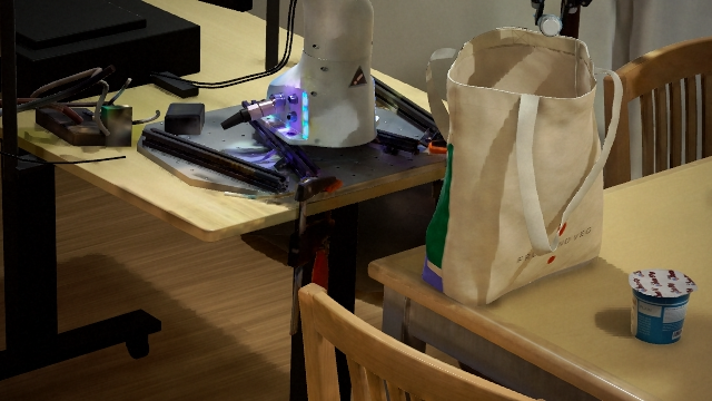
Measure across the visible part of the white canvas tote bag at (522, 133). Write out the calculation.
True size ~ 40.4 cm
Opposite edges: (520, 288), (525, 27)
Size in pixels = sqrt((525 - 520)**2 + (288 - 27)**2) = 261 px
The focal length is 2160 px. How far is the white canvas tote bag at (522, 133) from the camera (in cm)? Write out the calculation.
Depth = focal length * true size / size in pixels = 2160 * 40.4 / 261 = 334.3 cm
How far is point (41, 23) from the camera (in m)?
3.78
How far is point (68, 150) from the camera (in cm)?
351.9
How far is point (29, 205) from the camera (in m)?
4.30
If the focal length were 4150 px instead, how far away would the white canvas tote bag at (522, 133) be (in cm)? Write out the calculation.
Depth = focal length * true size / size in pixels = 4150 * 40.4 / 261 = 642.4 cm
